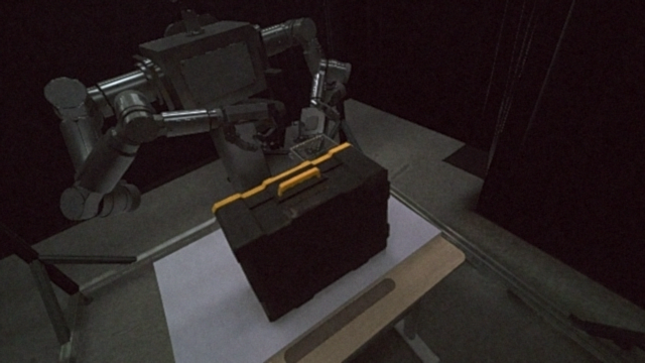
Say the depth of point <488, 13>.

1.897 m

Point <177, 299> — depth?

0.832 m

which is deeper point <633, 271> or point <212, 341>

point <633, 271>

